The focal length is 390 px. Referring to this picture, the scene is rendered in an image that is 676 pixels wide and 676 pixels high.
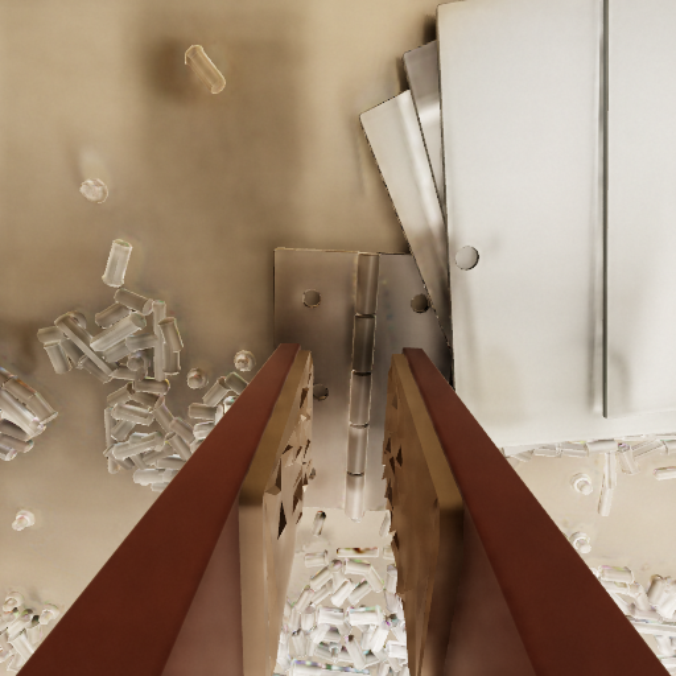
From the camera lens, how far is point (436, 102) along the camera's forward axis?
0.063 meters

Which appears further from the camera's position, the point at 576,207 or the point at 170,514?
the point at 576,207

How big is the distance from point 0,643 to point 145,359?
93 mm

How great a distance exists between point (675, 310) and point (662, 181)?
0.072 ft

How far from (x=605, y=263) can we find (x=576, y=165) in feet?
0.056

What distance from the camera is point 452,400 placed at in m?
0.048

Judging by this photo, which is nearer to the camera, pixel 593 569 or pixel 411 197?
pixel 411 197

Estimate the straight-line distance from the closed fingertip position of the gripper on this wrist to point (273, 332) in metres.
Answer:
0.022

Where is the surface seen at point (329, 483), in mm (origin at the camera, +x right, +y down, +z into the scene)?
(-2, 33, 87)

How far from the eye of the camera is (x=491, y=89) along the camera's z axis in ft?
0.201

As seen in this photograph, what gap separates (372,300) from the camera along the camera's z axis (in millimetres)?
73

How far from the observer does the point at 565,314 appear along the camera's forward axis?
0.071 m

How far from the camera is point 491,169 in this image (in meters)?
0.065

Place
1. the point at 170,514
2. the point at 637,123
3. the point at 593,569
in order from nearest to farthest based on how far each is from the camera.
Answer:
1. the point at 170,514
2. the point at 637,123
3. the point at 593,569

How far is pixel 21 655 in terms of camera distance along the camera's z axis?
0.334 feet

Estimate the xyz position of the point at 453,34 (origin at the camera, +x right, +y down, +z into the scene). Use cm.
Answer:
(1.8, -4.6, 5.9)

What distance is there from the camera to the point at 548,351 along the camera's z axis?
0.073 meters

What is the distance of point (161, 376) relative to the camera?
8.0 centimetres

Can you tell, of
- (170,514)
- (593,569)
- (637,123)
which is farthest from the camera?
(593,569)

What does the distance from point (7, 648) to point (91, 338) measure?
0.094 metres

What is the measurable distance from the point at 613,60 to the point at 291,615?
5.04 inches

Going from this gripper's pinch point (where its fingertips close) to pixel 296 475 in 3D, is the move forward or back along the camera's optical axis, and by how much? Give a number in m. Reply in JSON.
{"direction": "back", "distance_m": 0.020}

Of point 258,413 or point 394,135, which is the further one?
point 394,135

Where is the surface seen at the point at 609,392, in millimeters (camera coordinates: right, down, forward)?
(50, 10, 72)

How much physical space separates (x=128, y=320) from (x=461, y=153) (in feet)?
0.221

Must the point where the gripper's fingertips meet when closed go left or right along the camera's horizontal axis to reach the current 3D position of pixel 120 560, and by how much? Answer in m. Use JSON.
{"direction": "left", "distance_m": 0.016}

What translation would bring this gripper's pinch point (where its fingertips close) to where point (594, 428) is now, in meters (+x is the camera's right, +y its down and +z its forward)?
(0.049, 0.005, 0.006)
